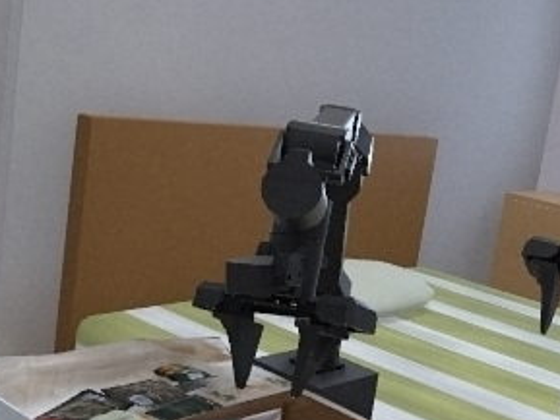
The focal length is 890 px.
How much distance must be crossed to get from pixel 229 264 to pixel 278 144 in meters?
0.144

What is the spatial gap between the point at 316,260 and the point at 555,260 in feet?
0.869

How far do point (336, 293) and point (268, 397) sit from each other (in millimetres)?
372

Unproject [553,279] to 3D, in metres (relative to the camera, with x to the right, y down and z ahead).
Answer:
(0.293, 0.075, 0.930)

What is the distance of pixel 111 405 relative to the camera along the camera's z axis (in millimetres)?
1108

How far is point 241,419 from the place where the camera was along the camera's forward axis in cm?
90.8

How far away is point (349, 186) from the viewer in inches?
46.17

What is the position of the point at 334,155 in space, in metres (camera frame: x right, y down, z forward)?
(0.055, -0.054, 0.900)

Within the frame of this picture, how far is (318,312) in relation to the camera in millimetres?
839

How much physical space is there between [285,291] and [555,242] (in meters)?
0.305

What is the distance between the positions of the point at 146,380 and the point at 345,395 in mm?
304

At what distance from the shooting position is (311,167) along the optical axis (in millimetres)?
824

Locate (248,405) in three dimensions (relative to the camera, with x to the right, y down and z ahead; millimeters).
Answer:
(-31, 203, 923)

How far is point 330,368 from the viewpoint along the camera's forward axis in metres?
1.353

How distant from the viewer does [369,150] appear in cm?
113.7

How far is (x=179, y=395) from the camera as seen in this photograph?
3.841 feet

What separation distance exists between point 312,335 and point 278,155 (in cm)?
19.0

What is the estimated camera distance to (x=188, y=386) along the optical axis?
3.956 feet
